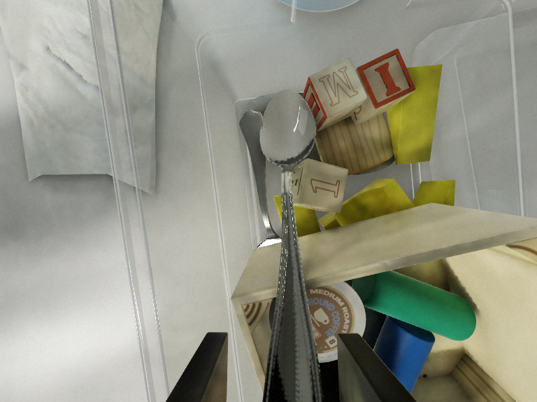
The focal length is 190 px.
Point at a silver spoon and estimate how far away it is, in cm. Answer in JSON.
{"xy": [294, 112], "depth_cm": 15.5}
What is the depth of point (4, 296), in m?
0.179
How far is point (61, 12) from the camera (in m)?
0.161
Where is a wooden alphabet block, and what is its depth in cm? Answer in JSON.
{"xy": [378, 75], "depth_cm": 12.6}
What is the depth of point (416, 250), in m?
0.079
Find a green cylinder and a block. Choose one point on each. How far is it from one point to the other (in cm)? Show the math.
Green cylinder: at (414, 309), depth ≈ 11.0 cm
Block: at (337, 88), depth ≈ 12.5 cm
Gap in the image plane ≈ 14.2 cm
Depth gap = 12.5 - 11.0 = 1.5 cm
Straight-line distance = √(gap in the image plane² + depth gap²) = √(14.2² + 1.5²) = 14.3 cm
